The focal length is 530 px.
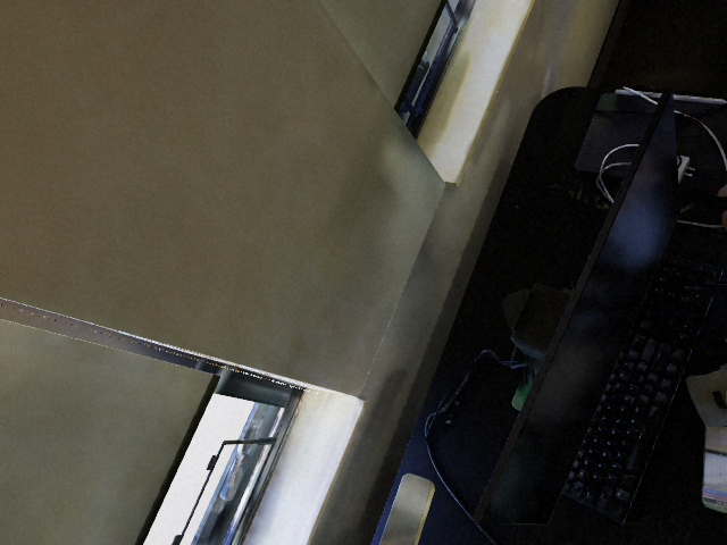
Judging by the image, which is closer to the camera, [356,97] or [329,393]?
[356,97]

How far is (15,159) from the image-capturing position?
46.4 cm

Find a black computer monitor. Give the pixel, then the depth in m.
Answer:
(563, 360), 0.600 m

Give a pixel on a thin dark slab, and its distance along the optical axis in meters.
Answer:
(602,139), 1.036 meters

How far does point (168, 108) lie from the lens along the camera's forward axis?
0.57 metres

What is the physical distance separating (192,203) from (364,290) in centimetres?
42.3

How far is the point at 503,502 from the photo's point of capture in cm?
58.3

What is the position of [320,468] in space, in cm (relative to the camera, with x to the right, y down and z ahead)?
(-8.3, 38.4, 103.0)

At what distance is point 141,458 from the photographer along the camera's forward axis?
0.73 metres

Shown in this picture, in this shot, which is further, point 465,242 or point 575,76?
point 575,76

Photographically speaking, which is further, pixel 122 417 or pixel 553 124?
pixel 553 124

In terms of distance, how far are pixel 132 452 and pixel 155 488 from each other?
3.38 inches

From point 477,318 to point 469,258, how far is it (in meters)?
0.33

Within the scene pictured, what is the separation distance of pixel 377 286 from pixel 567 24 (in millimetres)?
1031

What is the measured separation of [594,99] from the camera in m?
1.09

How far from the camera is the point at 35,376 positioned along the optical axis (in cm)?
58.3

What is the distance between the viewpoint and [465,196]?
1.23 meters

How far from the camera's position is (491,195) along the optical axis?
53.38 inches

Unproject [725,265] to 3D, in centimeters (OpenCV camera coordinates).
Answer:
(60.2, -1.2, 87.6)
